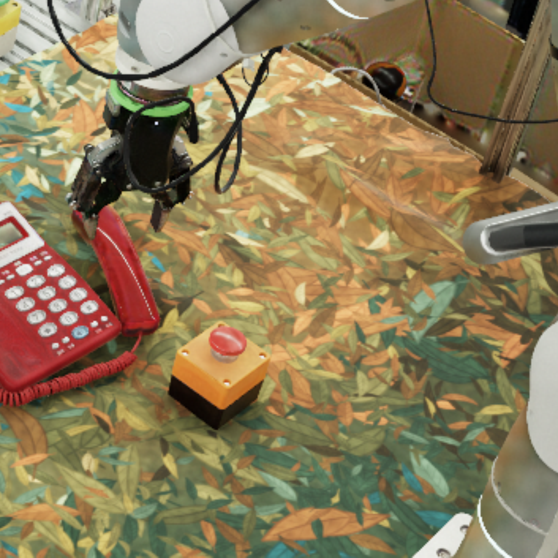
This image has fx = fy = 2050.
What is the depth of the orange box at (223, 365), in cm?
220.6
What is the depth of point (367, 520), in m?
2.068
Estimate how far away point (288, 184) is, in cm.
247.0
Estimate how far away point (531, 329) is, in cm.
234.2
